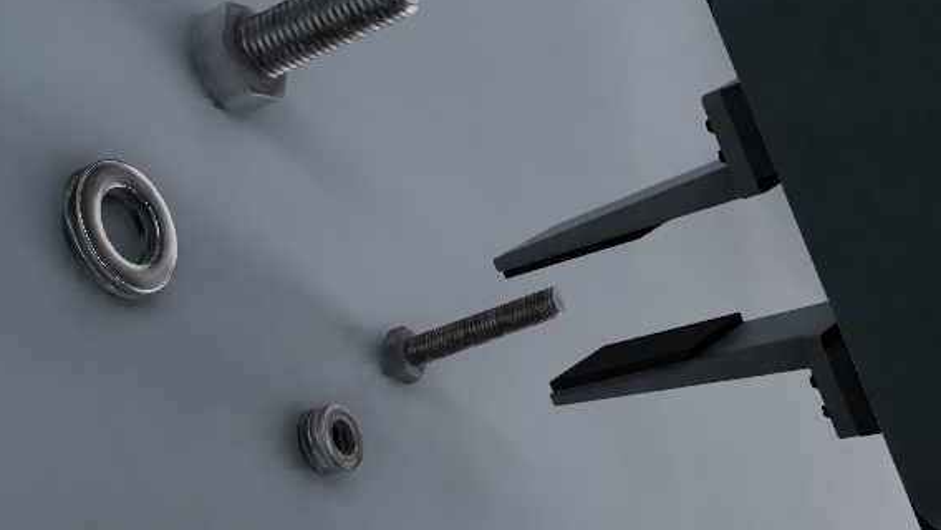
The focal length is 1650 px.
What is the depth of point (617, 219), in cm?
43.3
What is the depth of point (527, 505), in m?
0.57
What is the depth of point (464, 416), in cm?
55.4
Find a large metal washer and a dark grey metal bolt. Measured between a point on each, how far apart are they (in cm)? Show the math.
Large metal washer: pixel (105, 173), depth ≈ 42.0 cm
Dark grey metal bolt: pixel (400, 356), depth ≈ 51.7 cm
Difference in the image plane ≈ 8.7 cm
Depth difference = 51.7 - 42.0 = 9.7 cm
Total distance = √(difference in the image plane² + depth difference²) = √(8.7² + 9.7²) = 13.0 cm
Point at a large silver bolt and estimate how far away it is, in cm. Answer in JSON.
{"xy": [244, 45], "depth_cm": 48.2}
